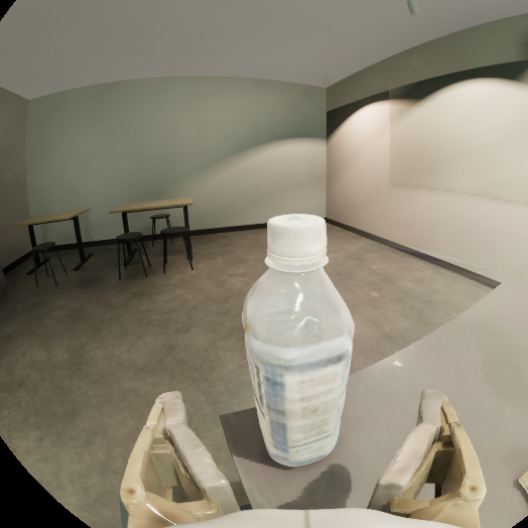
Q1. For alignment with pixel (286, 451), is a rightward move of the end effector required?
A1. Nope

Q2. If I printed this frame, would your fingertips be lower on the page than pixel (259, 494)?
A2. Nope

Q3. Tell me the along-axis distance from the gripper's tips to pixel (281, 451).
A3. 0.018 m

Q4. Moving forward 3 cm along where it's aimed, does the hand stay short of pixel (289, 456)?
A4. Nope

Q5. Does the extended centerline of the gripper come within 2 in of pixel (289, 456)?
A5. Nope

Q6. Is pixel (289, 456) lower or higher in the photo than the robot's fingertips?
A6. Lower

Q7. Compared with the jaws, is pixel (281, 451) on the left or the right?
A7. Left

